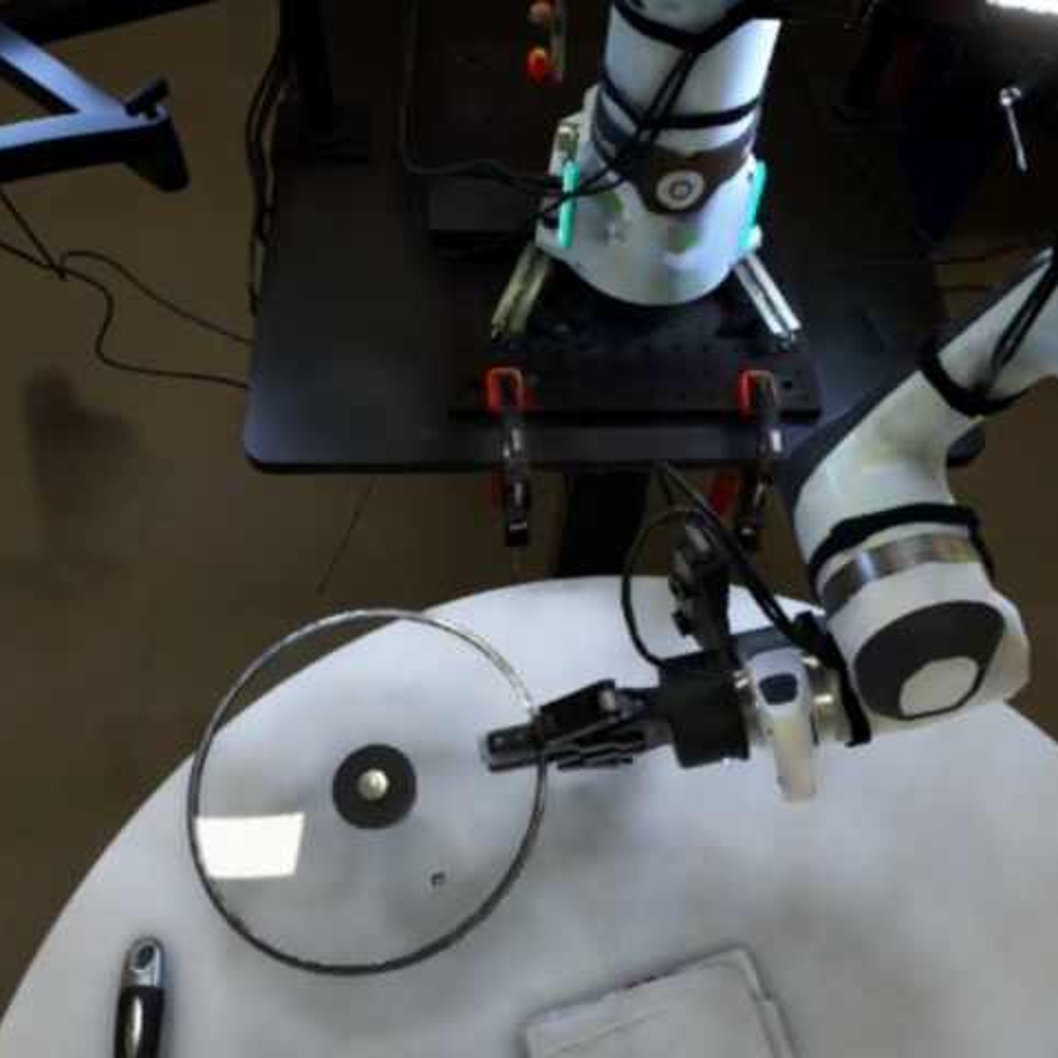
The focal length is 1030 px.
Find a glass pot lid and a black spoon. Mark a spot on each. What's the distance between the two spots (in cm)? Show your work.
Glass pot lid: pixel (404, 856), depth ≈ 68.8 cm
Black spoon: pixel (137, 1003), depth ≈ 66.7 cm
Offset in the image plane ≈ 19.2 cm
Depth offset = 68.8 - 66.7 = 2.1 cm
Total distance = sqrt(offset in the image plane^2 + depth offset^2) = sqrt(19.2^2 + 2.1^2) = 19.3 cm
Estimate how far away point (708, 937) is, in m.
0.733
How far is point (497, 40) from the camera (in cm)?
105.9
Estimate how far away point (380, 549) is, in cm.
169.0
